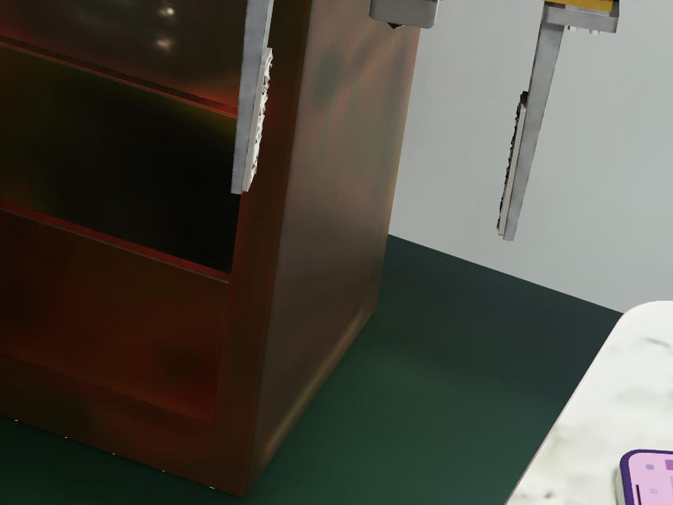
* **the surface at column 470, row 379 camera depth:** 2.61 meters
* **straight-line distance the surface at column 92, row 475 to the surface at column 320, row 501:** 0.19 meters
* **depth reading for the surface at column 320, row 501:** 2.44 meters
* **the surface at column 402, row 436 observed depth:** 2.53 meters
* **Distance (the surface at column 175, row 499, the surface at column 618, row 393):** 1.11 meters
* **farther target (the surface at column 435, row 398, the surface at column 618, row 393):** the surface at column 435, row 398
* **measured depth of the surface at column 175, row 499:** 2.42 meters
